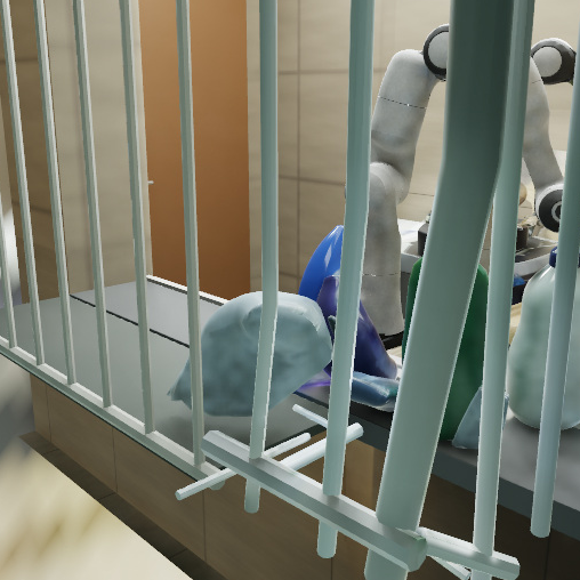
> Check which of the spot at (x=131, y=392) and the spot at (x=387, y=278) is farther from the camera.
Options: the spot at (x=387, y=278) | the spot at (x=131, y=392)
the spot at (x=387, y=278)
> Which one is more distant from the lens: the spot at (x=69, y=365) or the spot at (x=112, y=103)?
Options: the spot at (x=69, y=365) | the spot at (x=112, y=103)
the spot at (x=112, y=103)
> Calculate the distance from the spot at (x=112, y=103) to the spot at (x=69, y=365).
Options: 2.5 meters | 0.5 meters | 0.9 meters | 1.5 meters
0.9 meters
